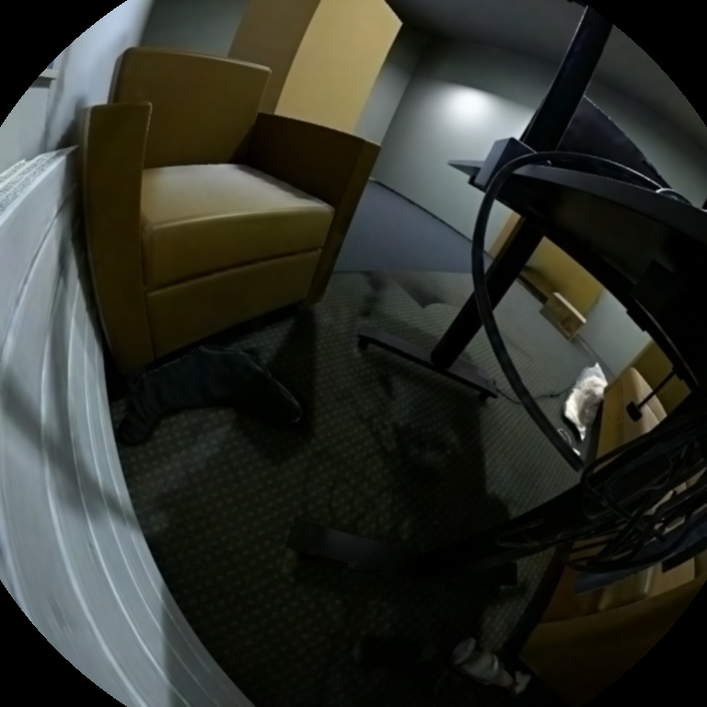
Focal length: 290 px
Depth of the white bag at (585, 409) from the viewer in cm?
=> 135.7 cm.
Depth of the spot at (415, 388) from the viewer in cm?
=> 105.7 cm.
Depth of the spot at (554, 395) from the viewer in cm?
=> 141.8 cm.
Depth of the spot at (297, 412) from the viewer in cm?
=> 76.2 cm.
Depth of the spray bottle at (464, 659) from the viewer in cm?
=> 36.2 cm.
